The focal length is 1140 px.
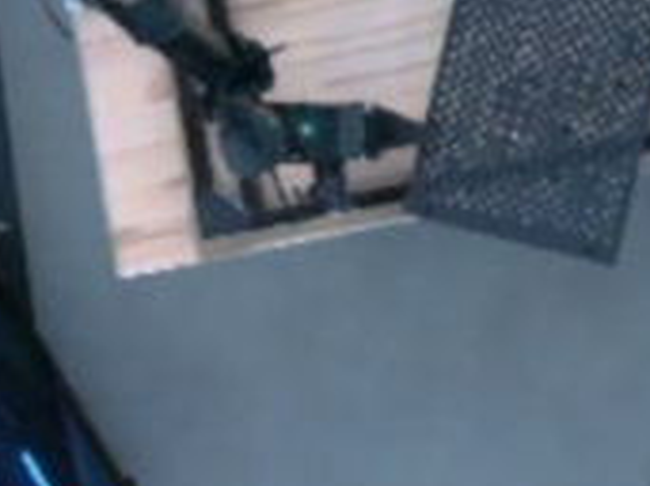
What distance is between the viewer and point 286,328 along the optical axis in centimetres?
217.6

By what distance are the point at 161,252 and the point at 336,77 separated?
0.295 m

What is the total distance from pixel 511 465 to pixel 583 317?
298 mm

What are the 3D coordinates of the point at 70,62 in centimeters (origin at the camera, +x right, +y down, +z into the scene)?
(-50.5, -35.9, 224.6)

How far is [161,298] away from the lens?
7.293 feet

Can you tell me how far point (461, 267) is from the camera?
2.108 meters

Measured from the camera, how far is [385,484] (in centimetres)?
214.8

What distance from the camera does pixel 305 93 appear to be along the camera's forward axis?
1.327m

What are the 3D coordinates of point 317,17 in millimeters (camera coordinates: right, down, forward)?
(-9, -266, 1322)

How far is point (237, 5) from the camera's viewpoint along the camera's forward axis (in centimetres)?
134.1

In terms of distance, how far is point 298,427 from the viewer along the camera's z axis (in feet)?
7.144

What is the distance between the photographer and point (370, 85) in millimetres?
1312

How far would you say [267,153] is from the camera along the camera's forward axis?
1089 mm

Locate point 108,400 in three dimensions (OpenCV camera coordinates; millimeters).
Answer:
(-420, 302, 2250)
